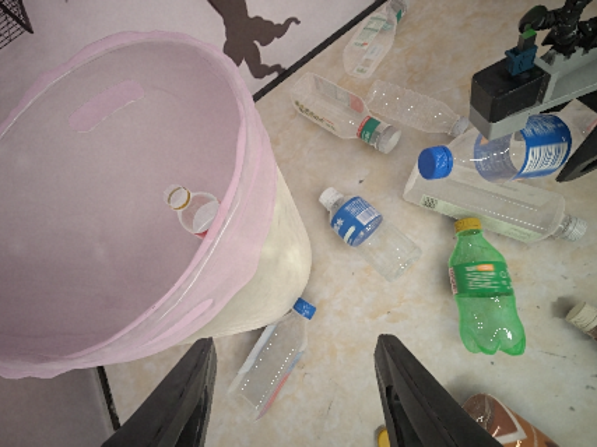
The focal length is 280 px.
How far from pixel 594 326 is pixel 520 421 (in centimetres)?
13.2

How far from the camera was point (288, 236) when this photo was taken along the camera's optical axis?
26.7 centimetres

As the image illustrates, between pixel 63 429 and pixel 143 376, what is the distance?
13.7 centimetres

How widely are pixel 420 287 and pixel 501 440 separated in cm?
16.9

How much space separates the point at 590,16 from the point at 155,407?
0.747 m

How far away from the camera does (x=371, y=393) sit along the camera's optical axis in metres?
0.361

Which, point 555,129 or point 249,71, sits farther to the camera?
point 249,71

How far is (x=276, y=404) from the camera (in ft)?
1.248

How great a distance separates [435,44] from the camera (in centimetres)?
52.2

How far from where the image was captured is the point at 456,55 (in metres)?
0.504

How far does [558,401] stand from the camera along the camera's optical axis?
322 millimetres

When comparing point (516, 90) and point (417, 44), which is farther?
point (417, 44)

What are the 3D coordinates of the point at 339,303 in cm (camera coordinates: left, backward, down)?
(-5.7, -40.7, 11.7)

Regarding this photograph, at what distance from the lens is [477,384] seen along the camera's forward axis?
34.2 cm

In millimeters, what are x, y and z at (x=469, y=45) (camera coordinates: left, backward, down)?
(-298, -505, -314)

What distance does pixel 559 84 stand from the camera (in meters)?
0.203
